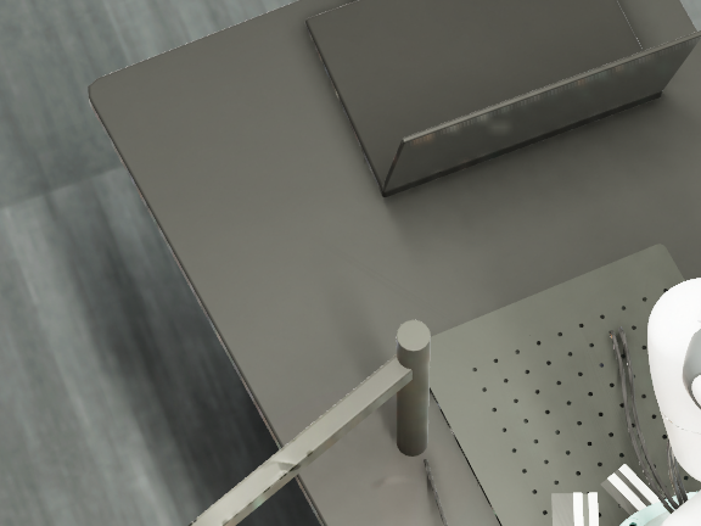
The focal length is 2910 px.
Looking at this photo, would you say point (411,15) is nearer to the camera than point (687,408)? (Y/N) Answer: N
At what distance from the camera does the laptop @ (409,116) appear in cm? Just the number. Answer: 326
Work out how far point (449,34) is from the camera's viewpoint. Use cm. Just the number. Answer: 330
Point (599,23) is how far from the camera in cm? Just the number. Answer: 330
